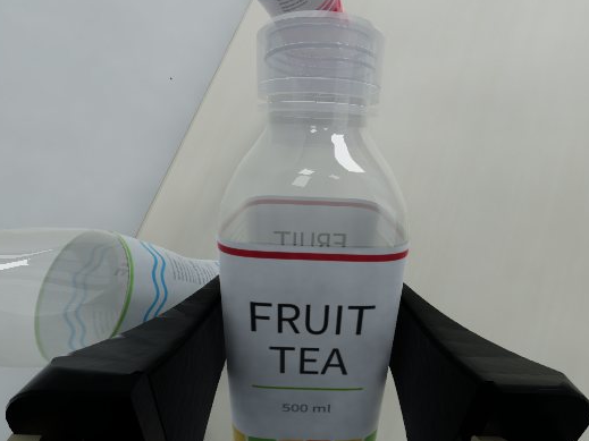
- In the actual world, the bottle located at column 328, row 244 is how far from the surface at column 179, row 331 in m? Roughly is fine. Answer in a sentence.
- The distance separating the bottle located at column 328, row 244 and the surface at column 179, row 331 is roughly 0.04 meters.
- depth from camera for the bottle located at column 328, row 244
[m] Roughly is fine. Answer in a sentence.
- The camera's distance to the bottle located at column 328, row 244 comes out to 0.07 meters.
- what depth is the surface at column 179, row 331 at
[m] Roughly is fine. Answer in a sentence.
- The surface at column 179, row 331 has a depth from the camera of 0.07 meters.
